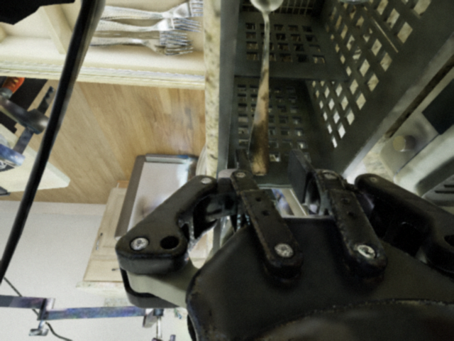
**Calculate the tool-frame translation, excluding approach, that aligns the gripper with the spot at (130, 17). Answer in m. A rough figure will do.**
0.15 m left, then 0.10 m up.

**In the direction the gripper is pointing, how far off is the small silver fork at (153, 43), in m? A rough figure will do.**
Around 0.24 m.

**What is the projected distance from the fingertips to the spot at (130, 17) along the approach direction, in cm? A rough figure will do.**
Around 23 cm.

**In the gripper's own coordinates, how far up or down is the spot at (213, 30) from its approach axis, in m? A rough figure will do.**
0.08 m up.

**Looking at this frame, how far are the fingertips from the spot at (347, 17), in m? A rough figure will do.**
Around 0.12 m.

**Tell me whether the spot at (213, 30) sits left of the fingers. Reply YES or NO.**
YES.

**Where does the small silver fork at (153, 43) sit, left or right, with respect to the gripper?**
Left.

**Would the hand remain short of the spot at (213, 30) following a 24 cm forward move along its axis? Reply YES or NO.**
NO.

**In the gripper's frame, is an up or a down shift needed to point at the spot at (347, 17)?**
Up.

